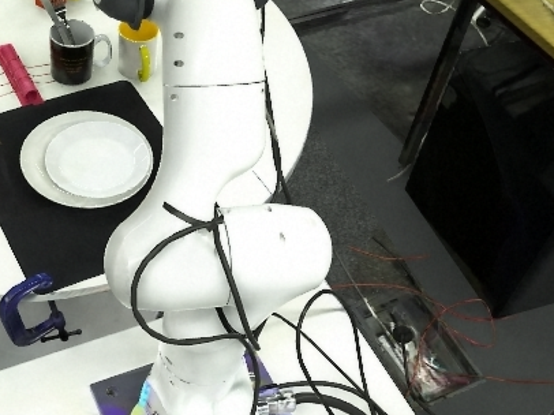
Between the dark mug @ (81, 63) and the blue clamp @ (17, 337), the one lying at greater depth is the dark mug.
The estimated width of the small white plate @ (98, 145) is 0.19 meters.
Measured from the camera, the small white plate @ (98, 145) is 1.57 meters away.
